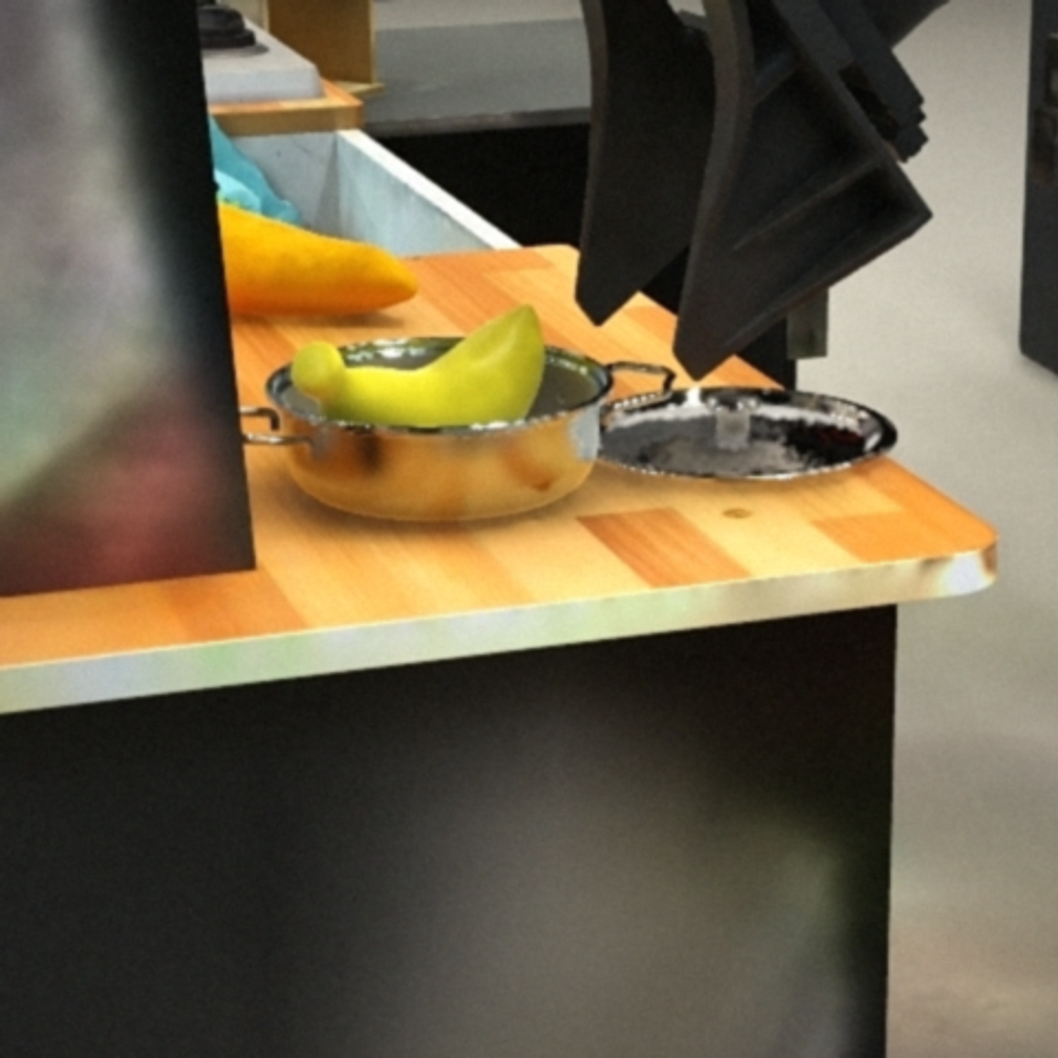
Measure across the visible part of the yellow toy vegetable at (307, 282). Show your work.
Real span ≈ 2.9 cm
Edge pixels: (298, 317), (321, 236)
Span in the image = √((321 - 298)² + (317 - 236)²) = 84 px
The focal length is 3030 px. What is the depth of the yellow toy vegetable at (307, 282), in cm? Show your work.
Distance from the camera = focal length × real span / span in the image = 3030 × 2.9 / 84 = 104.6 cm
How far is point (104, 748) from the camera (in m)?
0.797
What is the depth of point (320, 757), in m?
0.820
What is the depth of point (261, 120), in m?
1.447
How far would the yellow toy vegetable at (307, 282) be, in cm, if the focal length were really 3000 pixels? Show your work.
Distance from the camera = focal length × real span / span in the image = 3000 × 2.9 / 84 = 103.6 cm
